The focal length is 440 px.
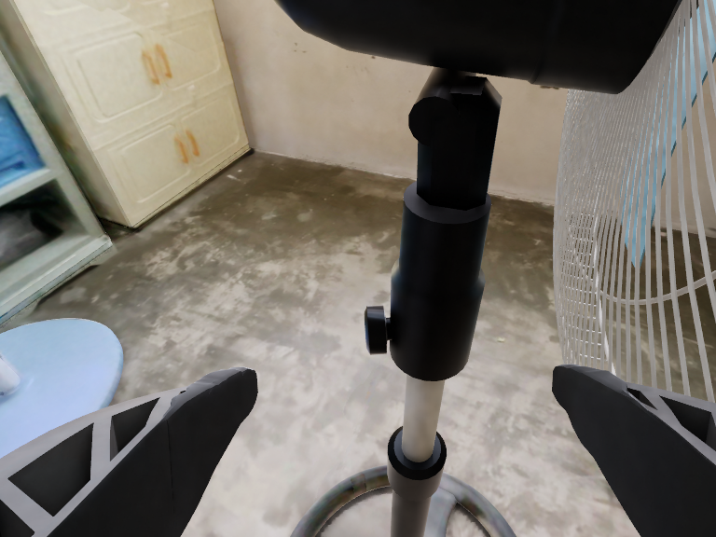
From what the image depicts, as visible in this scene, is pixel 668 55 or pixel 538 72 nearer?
pixel 668 55

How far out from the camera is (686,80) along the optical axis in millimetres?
115

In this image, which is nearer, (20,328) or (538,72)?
(538,72)

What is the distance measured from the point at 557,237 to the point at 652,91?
14.3 cm

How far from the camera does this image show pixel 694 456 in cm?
6.3

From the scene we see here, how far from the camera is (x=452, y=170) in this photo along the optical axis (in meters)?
0.189

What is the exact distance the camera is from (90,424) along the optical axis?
0.082 meters

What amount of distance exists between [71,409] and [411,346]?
3.352 ft

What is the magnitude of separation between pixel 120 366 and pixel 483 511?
87.5cm

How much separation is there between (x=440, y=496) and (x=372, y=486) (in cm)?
12.8

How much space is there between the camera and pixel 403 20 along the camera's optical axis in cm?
14.9

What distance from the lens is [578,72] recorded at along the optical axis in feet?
0.483

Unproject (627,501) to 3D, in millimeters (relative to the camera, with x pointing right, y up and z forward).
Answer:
(53, -45, 82)

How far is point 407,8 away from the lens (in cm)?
14.5

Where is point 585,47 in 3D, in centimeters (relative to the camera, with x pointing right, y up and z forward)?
(7.4, 7.1, 13.7)

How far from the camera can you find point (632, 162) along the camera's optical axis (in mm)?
145

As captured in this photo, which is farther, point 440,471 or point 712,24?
point 440,471
